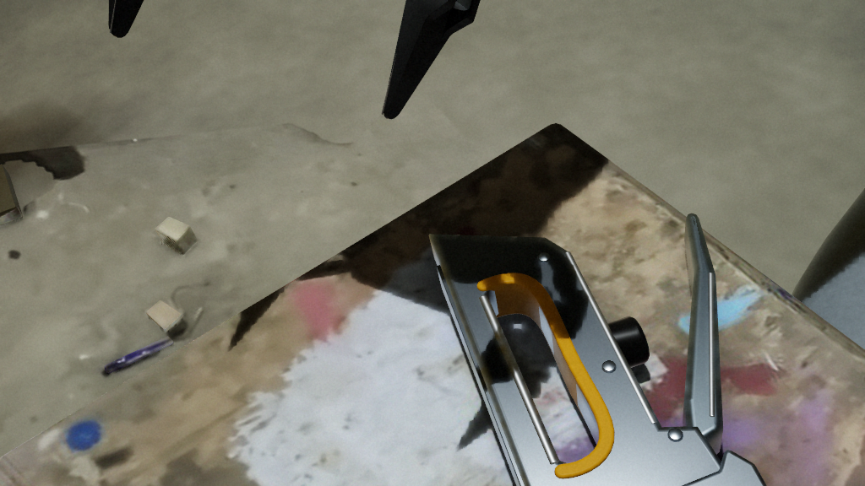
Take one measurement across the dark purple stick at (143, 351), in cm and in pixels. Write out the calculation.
Real span ≈ 7.5 cm
Opposite edges: (105, 370), (171, 339)
Span in pixels = √((171 - 105)² + (370 - 339)²) = 73 px
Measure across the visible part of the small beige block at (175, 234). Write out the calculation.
Real span ≈ 4.4 cm
Opposite edges: (163, 221), (189, 248)
Span in pixels = √((189 - 163)² + (248 - 221)²) = 37 px
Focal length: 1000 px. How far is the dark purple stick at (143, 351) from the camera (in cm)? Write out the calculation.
Distance = focal length × real span / span in pixels = 1000 × 7.5 / 73 = 102.7 cm
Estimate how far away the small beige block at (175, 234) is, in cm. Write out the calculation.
Distance = focal length × real span / span in pixels = 1000 × 4.4 / 37 = 118.9 cm
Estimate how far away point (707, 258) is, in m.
0.394
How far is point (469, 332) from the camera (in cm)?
38.9
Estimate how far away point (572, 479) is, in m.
0.344
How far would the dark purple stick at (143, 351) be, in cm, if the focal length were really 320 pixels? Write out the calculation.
Distance = focal length × real span / span in pixels = 320 × 7.5 / 73 = 32.9 cm
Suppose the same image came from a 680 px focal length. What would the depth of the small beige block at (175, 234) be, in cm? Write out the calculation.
Distance = focal length × real span / span in pixels = 680 × 4.4 / 37 = 80.9 cm
